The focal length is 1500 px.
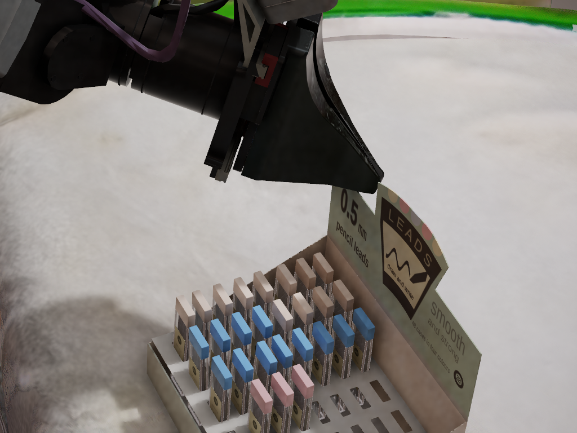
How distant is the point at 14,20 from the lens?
2.406 ft

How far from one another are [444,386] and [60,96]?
0.275 metres

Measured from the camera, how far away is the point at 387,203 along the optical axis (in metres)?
0.869

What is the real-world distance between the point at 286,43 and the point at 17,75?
148 mm

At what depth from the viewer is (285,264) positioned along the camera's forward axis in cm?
95.5

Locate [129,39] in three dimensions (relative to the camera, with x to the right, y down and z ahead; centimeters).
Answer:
(-8.4, -9.4, 79.5)

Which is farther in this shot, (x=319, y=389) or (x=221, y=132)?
(x=319, y=389)

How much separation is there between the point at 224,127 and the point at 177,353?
0.544ft

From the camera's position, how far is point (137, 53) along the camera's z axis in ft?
2.726

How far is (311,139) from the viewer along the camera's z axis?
860 millimetres

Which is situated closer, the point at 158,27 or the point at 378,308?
the point at 158,27

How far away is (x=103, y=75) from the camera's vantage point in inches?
31.85

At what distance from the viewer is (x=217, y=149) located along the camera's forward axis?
0.853 meters

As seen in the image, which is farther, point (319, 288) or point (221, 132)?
point (319, 288)

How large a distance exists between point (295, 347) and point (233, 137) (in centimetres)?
13.2

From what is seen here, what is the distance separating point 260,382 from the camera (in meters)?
0.866

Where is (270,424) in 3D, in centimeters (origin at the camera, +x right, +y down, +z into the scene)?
(-1.1, 12.4, 89.6)
